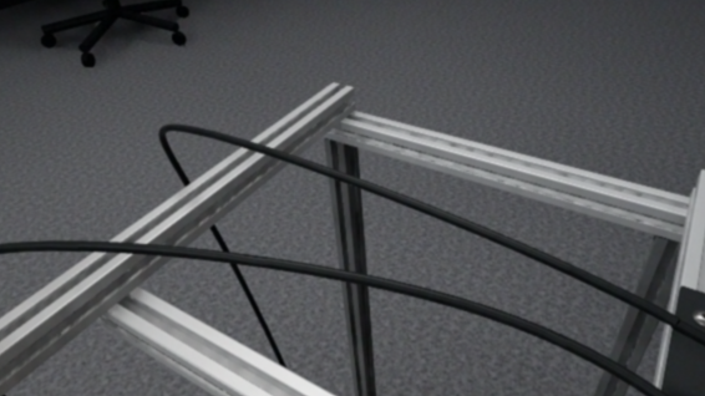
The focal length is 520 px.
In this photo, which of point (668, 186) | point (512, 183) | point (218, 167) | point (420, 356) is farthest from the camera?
point (668, 186)

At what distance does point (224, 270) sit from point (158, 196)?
0.371 meters

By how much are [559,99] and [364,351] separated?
1367mm

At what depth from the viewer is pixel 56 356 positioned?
39.71 inches

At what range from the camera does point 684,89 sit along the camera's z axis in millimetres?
1663

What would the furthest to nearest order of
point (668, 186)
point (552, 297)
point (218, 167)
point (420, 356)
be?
point (668, 186)
point (552, 297)
point (420, 356)
point (218, 167)

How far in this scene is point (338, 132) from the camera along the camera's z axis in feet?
1.348

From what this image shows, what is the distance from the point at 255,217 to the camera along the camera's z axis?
1.295m

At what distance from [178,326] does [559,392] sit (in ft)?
2.619

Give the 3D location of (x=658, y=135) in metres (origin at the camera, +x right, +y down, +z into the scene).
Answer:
(0.886, -0.182, 1.461)

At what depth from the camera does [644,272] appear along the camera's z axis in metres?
0.322

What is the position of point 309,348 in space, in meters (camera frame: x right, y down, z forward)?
(-0.080, 0.283, 0.979)

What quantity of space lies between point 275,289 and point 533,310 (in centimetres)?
52.8

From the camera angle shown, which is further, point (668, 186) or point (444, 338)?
point (668, 186)

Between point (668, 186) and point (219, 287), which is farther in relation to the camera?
point (668, 186)

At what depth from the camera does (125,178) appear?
1.469 m

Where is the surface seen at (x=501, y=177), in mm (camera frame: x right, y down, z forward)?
(102, -14, 349)

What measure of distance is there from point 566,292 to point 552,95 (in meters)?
0.872

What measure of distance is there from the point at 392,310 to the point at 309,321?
0.549 feet

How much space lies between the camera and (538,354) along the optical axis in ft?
3.051

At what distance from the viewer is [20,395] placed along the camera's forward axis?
949 millimetres

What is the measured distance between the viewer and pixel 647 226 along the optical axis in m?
0.303

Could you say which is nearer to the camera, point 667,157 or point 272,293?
point 272,293
